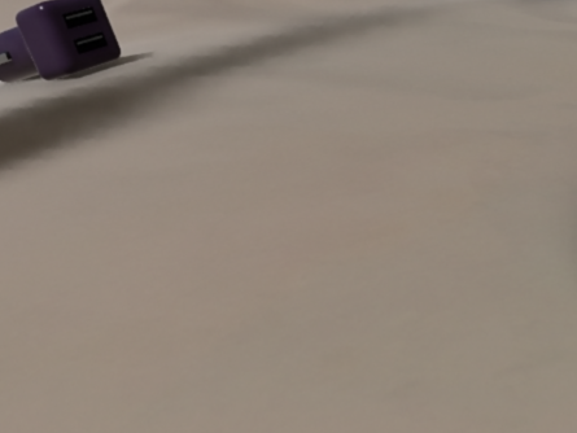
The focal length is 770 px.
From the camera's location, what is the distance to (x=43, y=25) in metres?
0.278

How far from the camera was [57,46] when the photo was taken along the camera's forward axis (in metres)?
0.279

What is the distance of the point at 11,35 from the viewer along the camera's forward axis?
30.3 centimetres

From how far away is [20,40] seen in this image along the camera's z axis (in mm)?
297

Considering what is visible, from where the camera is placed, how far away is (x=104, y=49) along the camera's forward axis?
0.955 feet

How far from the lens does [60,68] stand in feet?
0.927

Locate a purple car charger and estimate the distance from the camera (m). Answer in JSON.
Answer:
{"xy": [79, 26], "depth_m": 0.285}

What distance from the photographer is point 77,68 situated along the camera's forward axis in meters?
0.284

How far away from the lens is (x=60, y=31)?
27.9cm
